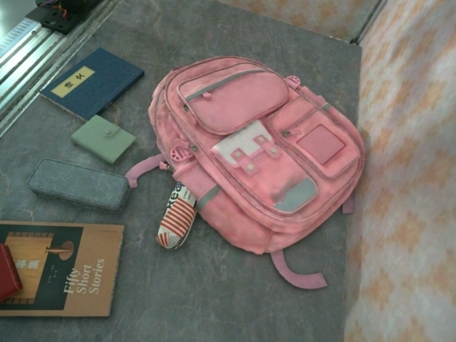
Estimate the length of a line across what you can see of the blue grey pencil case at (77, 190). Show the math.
Physical size: about 6.9 cm
Edges: (74, 204), (83, 166)
Size in pixels = sqrt((83 - 74)^2 + (204 - 166)^2) = 39 px
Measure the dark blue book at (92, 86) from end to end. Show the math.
Physical size: about 18.6 cm
Edges: (62, 109), (126, 61)
Size in pixels = sqrt((126 - 62)^2 + (109 - 61)^2) = 80 px
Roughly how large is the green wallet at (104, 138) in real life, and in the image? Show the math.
Physical size: about 10.3 cm
Edges: (82, 126), (127, 152)
Size in pixels = sqrt((127 - 82)^2 + (152 - 126)^2) = 52 px
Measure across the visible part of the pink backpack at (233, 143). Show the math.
Physical size: about 46.9 cm
Edges: (152, 95), (350, 213)
Size in pixels = sqrt((350 - 152)^2 + (213 - 95)^2) = 230 px
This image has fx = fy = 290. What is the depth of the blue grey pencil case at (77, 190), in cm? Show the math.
Distance from the camera = focal length * physical size / size in pixels = 290 * 6.9 / 39 = 51.3 cm
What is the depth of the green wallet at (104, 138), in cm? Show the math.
Distance from the camera = focal length * physical size / size in pixels = 290 * 10.3 / 52 = 57.4 cm
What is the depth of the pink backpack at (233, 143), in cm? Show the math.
Distance from the camera = focal length * physical size / size in pixels = 290 * 46.9 / 230 = 59.1 cm
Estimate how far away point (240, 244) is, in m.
0.499
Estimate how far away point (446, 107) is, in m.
0.413
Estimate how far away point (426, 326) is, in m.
0.323
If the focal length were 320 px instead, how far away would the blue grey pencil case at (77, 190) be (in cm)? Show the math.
Distance from the camera = focal length * physical size / size in pixels = 320 * 6.9 / 39 = 56.6 cm
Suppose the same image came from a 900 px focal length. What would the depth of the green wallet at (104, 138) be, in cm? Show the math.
Distance from the camera = focal length * physical size / size in pixels = 900 * 10.3 / 52 = 178.3 cm
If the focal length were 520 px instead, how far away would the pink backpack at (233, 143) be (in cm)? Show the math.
Distance from the camera = focal length * physical size / size in pixels = 520 * 46.9 / 230 = 106.0 cm
